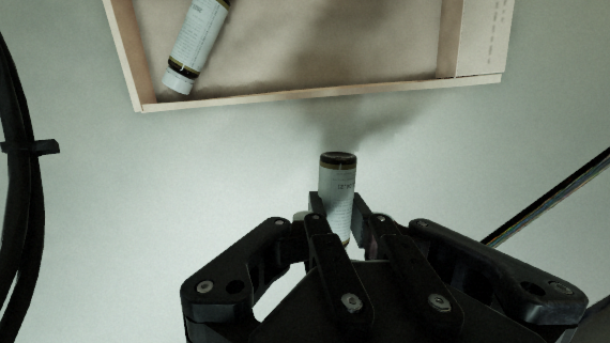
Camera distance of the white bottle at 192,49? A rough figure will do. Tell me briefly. About 7in from the camera.
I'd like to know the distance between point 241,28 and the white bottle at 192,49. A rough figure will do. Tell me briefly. 2in
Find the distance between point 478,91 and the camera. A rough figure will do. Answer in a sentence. I'd estimate 9in.
